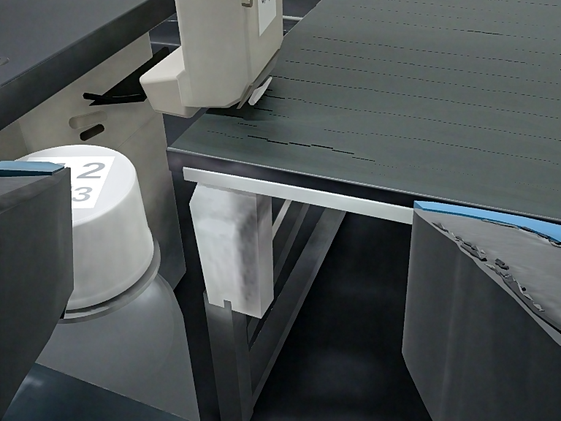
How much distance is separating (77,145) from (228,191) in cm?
4.7

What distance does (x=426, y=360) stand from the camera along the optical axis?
77 mm

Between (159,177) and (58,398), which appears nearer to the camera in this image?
(58,398)

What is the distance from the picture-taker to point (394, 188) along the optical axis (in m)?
0.153

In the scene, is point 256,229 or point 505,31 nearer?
point 256,229

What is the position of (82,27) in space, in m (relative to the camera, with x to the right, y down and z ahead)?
(-0.065, -0.060, 0.178)

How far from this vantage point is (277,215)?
0.950ft

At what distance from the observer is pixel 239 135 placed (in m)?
0.177

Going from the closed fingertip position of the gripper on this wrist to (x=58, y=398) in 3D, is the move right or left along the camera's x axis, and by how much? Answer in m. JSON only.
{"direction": "left", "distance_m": 0.036}

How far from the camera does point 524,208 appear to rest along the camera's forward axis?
0.477ft

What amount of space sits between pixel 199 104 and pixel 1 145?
73mm

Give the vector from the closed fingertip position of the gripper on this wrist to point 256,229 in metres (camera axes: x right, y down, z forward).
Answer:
(-0.002, 0.000, 0.077)

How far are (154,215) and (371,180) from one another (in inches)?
6.37

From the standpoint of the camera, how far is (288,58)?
228 millimetres

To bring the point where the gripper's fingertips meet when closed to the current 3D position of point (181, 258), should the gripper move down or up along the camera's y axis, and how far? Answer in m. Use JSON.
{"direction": "down", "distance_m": 0.023}

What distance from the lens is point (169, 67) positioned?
0.192 meters

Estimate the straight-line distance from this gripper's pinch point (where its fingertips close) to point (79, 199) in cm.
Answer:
5.8

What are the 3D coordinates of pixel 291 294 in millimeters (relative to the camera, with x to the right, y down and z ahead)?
(7, 49, 314)

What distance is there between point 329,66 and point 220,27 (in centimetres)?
6.6

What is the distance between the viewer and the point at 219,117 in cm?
18.7

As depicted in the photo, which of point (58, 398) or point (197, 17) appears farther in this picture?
point (197, 17)

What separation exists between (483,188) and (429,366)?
3.53 inches

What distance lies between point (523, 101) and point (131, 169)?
139 millimetres

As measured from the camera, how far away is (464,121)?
0.184 m

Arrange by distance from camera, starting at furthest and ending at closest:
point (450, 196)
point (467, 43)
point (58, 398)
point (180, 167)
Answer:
point (467, 43) → point (180, 167) → point (450, 196) → point (58, 398)

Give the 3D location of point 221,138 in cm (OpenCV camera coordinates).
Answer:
(-1.9, -2.3, 17.6)

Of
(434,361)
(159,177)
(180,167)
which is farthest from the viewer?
(159,177)
